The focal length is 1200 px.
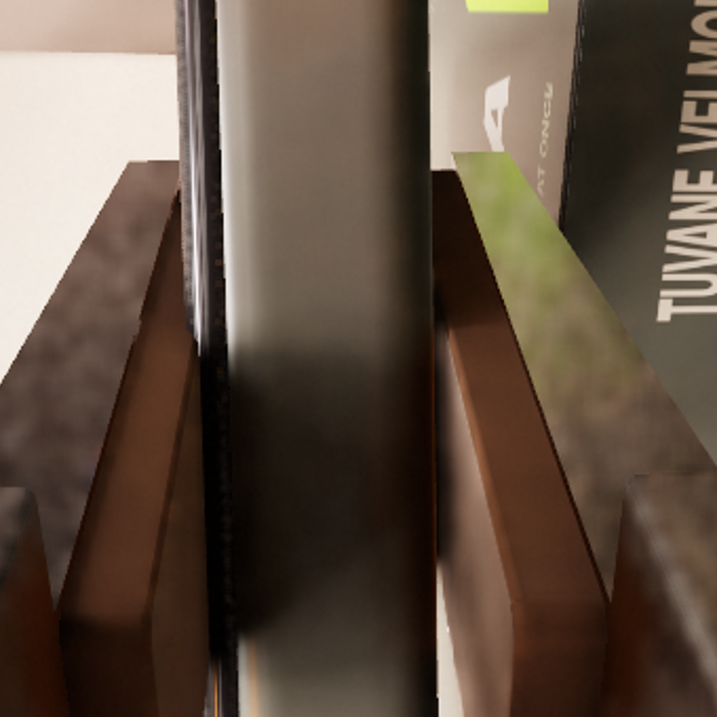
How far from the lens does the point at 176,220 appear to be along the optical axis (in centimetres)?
7.2

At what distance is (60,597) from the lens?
3.9cm

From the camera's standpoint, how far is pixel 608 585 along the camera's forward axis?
4.0cm

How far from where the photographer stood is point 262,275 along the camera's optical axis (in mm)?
57

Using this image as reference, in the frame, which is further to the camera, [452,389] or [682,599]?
[452,389]

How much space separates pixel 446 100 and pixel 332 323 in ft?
0.626

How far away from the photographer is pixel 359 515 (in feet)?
0.190

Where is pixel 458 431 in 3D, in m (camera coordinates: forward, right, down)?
(0.054, 0.004, 0.003)

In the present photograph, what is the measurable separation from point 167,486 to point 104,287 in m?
0.019

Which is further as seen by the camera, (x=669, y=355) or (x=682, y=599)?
(x=669, y=355)

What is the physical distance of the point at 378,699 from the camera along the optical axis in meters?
0.059

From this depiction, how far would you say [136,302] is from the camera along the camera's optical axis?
60 mm

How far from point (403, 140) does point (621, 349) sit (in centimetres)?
1.4

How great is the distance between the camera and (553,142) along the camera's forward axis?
186 mm

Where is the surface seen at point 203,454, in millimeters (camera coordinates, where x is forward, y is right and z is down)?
(58, -8, 5)

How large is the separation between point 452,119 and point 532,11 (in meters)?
0.044

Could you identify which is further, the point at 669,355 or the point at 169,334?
the point at 669,355
